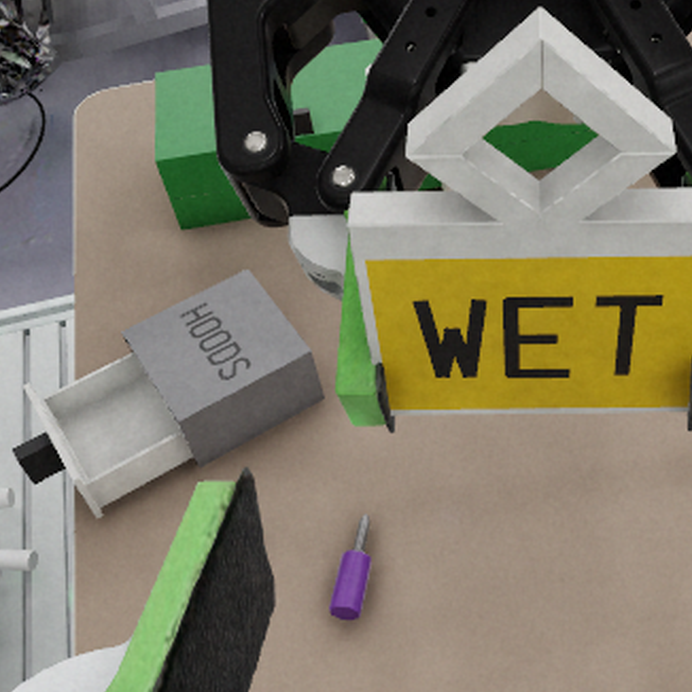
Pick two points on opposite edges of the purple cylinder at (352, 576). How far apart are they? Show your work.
Actual size: about 6.1 cm
Edge pixels: (343, 619), (366, 514)
Apparent size = sqrt((366 - 343)^2 + (619 - 514)^2) = 107 px
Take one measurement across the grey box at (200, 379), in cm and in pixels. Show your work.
Actual size: about 17.3 cm
Edge pixels: (22, 469), (297, 331)
Apparent size = sqrt((297 - 22)^2 + (469 - 331)^2) = 308 px
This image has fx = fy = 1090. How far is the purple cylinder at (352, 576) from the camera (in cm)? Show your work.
Distance from the camera = focal length * actual size / apparent size = 1090 * 6.1 / 107 = 62.1 cm
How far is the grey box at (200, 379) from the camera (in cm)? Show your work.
Distance from the camera = focal length * actual size / apparent size = 1090 * 17.3 / 308 = 61.2 cm
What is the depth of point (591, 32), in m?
0.225
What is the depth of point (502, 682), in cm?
55.8
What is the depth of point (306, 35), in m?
0.243
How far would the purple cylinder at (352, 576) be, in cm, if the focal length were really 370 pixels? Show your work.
Distance from the camera = focal length * actual size / apparent size = 370 * 6.1 / 107 = 21.1 cm
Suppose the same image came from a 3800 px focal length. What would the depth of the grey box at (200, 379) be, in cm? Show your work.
Distance from the camera = focal length * actual size / apparent size = 3800 * 17.3 / 308 = 213.4 cm
